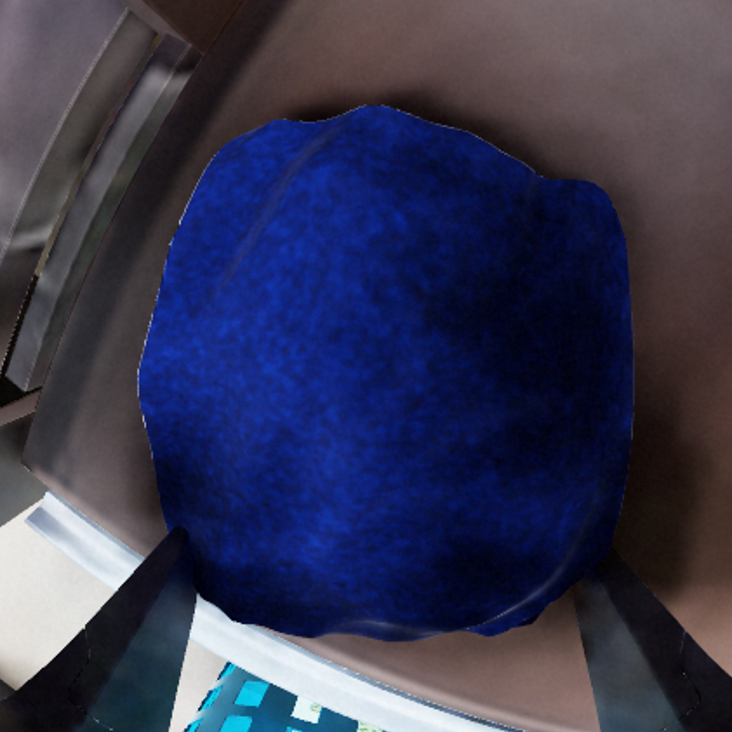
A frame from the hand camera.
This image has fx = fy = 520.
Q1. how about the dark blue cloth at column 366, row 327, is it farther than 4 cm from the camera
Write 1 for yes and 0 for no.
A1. 1

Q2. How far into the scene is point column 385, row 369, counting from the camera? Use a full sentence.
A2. The picture puts point column 385, row 369 at a depth of 8.6 cm.

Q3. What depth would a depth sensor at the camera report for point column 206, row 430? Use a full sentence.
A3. From the viewpoint of this photo, point column 206, row 430 is 10.1 cm away.

